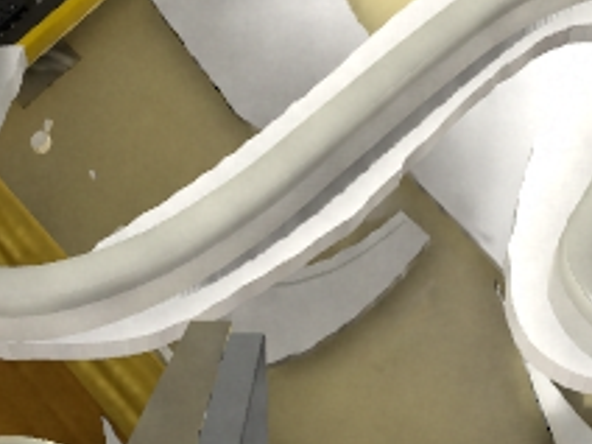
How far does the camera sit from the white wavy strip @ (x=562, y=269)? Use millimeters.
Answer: 167 mm
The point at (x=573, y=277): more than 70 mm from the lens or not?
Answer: yes
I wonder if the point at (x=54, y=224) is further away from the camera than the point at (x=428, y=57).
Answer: yes
